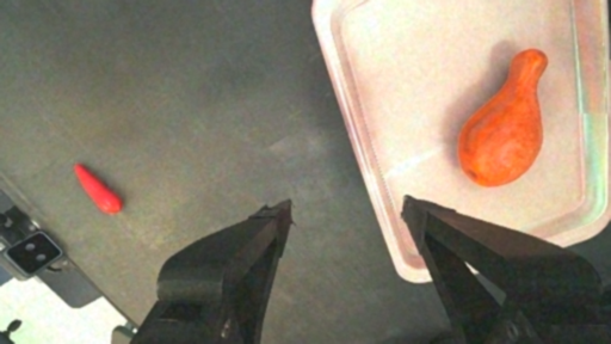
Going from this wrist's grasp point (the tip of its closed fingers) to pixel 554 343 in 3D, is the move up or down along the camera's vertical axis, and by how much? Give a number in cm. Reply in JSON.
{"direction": "down", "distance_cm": 2.1}

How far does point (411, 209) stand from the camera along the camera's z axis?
0.13 metres

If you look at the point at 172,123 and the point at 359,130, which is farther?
the point at 172,123

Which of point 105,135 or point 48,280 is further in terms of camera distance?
point 48,280

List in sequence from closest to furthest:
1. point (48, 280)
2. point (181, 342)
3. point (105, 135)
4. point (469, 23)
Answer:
point (181, 342) < point (469, 23) < point (105, 135) < point (48, 280)

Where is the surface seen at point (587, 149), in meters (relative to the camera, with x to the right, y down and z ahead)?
(0.186, -0.015, 0.179)

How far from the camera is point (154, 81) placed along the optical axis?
0.29 meters

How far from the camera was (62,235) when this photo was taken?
0.37m

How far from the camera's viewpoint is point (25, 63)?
0.29 meters

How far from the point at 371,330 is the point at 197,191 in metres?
0.31

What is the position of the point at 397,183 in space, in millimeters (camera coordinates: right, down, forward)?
(67, 8, 196)

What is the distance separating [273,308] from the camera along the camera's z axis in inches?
15.33

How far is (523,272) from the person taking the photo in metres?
0.07

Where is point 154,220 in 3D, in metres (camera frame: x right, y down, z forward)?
(-0.195, 0.063, 0.351)

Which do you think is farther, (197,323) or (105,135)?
(105,135)

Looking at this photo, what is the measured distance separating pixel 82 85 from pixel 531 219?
44.3 centimetres

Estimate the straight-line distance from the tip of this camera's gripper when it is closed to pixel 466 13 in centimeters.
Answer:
13.1

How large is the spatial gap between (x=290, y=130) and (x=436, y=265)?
0.22 metres

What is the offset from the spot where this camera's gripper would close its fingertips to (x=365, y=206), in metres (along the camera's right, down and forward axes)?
(0.050, 0.025, 0.179)

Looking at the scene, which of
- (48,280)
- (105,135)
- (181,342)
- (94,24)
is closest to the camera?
(181,342)

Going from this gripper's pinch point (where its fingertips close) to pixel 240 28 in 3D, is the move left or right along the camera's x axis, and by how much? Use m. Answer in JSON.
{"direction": "left", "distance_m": 0.088}

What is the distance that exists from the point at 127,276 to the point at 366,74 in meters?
0.42

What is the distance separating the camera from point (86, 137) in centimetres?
31.9

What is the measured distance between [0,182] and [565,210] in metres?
0.59

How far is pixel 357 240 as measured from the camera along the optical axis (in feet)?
1.13

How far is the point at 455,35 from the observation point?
16.3 cm

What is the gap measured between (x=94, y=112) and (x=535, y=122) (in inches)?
15.76
